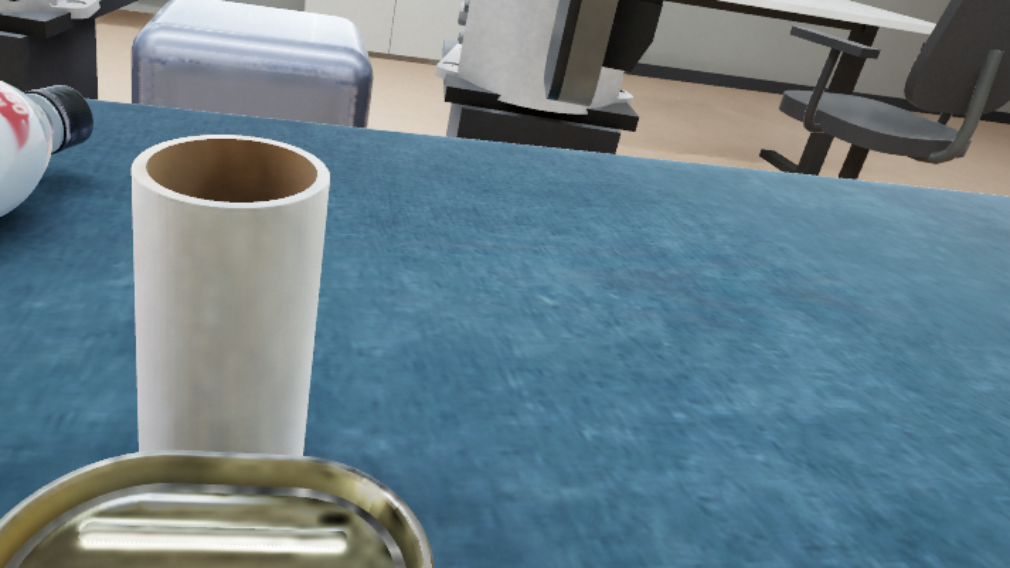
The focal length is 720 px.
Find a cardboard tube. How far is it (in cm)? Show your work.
Pixel: (240, 360)
Endpoints: (134, 291), (318, 296)
Size in the image = sqrt((318 - 134)^2 + (296 - 291)^2) = 184 px
True size: about 4.4 cm
Distance from the camera = focal length * true size / size in the image = 720 * 4.4 / 184 = 17.2 cm
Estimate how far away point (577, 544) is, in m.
0.21
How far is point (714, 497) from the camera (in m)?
0.24
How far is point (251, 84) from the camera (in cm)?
62.5
